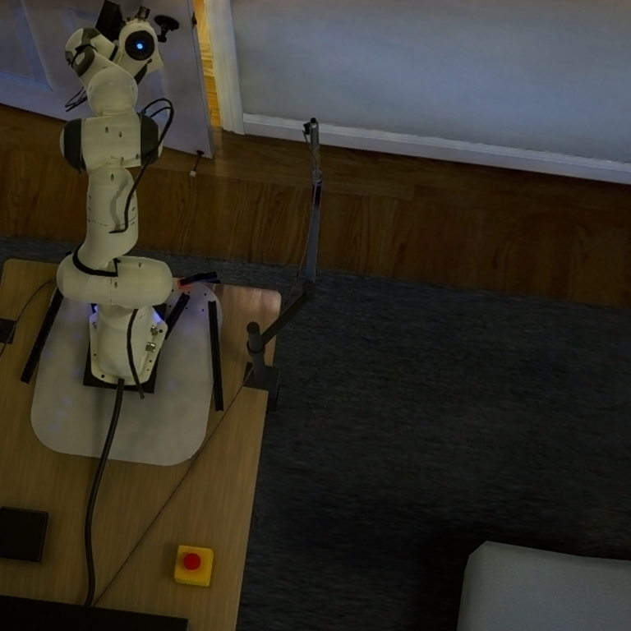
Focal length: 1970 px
What's the depth to the emergency stop box seen at (188, 566)?
A. 29 feet
B. 15 feet

B. 15 feet

What's the depth to the spot at (65, 285)?
A. 14 feet
B. 25 feet

A. 14 feet

What's the depth to the spot at (117, 407)?
A. 15 feet
B. 42 feet
C. 25 feet

A. 15 feet

What's the depth to the spot at (310, 545)?
A. 18 feet
B. 10 feet
C. 58 feet
D. 32 feet

A. 18 feet

What's the depth to the spot at (548, 40)?
A. 35 feet
B. 16 feet

B. 16 feet

What's the depth to the spot at (124, 489)?
A. 27 feet
B. 15 feet

B. 15 feet

Estimate, in the real 3D scene, the distance from the spot at (124, 489) to the spot at (559, 474).
A. 2 feet
B. 5 feet
C. 8 feet

B. 5 feet

What's the spatial distance between the emergency stop box seen at (188, 566) and the spot at (522, 122)?
A. 5 feet
B. 44 feet
C. 22 feet
D. 11 feet

A. 5 feet

